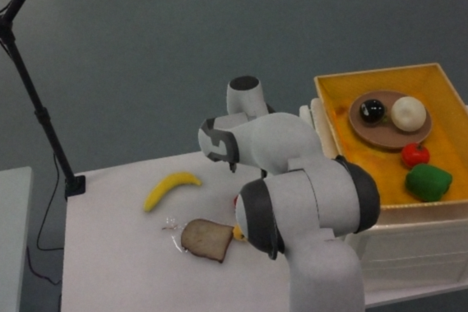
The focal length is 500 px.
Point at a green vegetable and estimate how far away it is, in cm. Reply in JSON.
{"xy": [431, 183], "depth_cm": 104.9}
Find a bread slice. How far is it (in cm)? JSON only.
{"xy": [213, 244], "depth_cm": 140.1}
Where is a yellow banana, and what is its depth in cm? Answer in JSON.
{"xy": [189, 177], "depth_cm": 155.4}
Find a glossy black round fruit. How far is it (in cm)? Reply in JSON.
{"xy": [367, 113], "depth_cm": 120.8}
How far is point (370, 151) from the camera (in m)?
1.192
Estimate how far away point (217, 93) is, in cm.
296.2
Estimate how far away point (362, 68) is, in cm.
302.3
